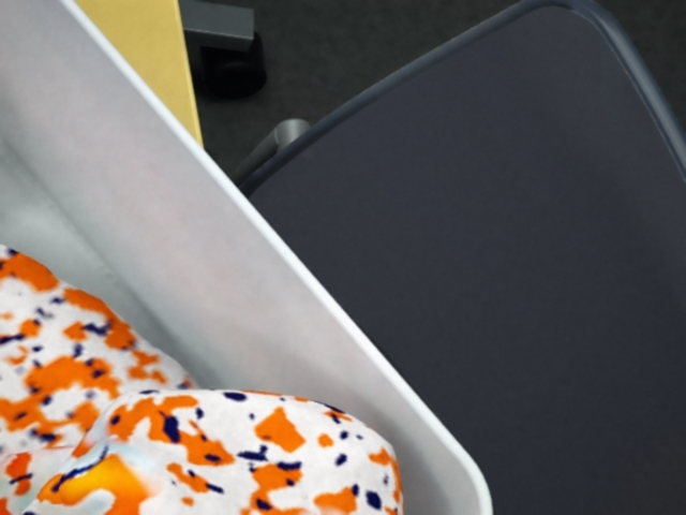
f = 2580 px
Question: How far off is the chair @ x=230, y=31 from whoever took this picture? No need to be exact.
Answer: 92 inches

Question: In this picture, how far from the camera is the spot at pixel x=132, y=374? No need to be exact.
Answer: 43 inches

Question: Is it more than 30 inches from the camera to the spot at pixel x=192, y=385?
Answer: yes

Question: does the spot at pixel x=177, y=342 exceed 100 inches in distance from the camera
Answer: no

